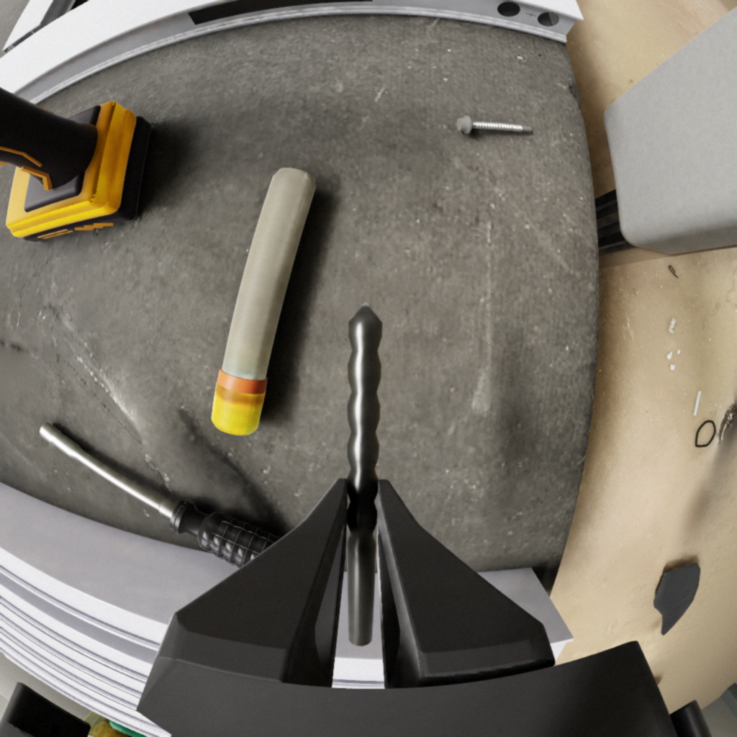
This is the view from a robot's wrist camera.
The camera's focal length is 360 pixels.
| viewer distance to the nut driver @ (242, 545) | 20 centimetres. |
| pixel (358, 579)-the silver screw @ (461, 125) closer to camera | Pixel (358, 579). |
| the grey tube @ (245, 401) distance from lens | 19 centimetres. |
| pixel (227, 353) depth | 19 centimetres. |
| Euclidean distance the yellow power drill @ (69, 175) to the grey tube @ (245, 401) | 18 centimetres. |
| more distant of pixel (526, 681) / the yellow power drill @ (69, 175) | The yellow power drill @ (69, 175). |
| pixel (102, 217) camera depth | 18 centimetres. |
